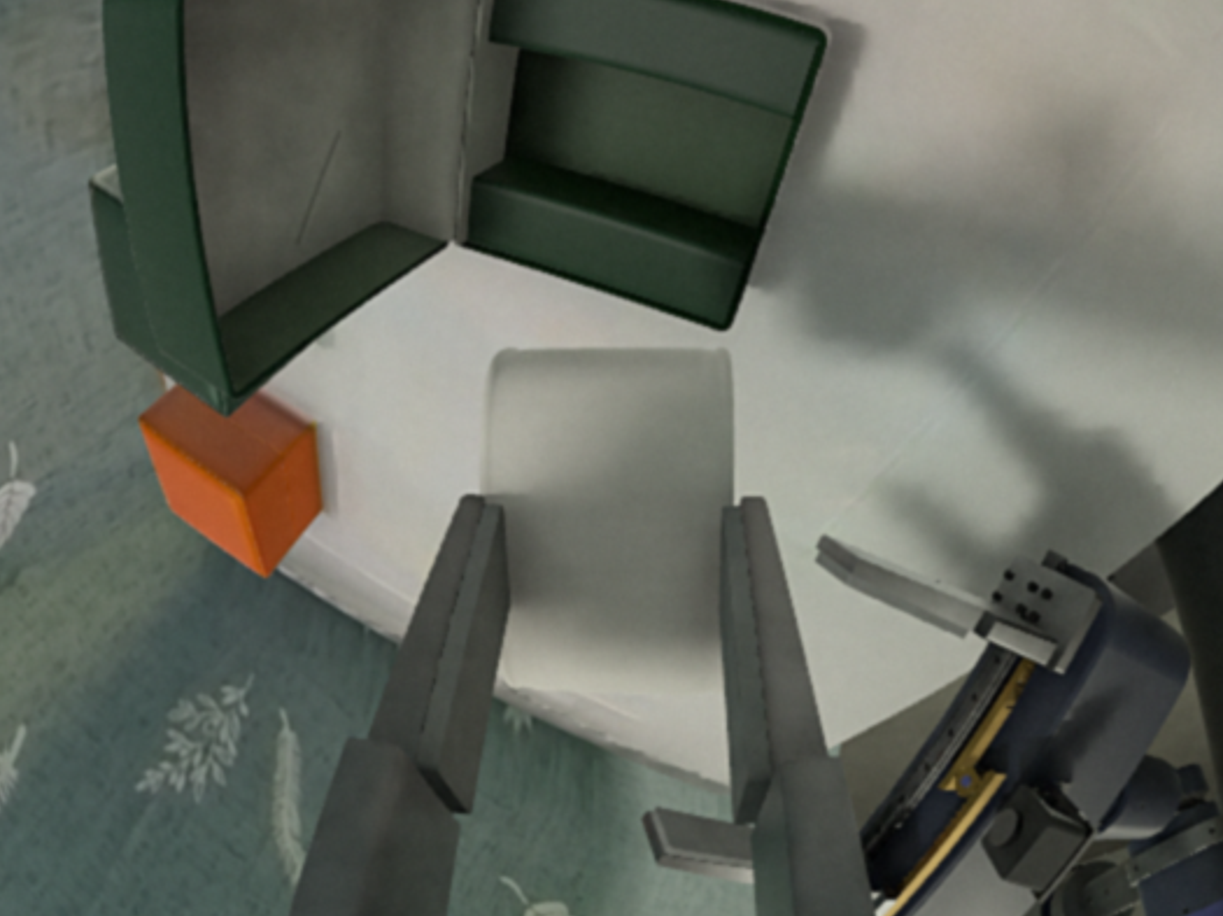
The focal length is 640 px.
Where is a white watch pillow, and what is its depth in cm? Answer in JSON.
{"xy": [660, 441], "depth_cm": 10.4}
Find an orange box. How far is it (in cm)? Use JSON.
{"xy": [269, 469], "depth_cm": 33.1}
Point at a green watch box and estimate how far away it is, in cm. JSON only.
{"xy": [308, 166], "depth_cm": 16.8}
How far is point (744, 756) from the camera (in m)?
0.068
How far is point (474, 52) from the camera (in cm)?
16.6
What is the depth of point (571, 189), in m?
0.206
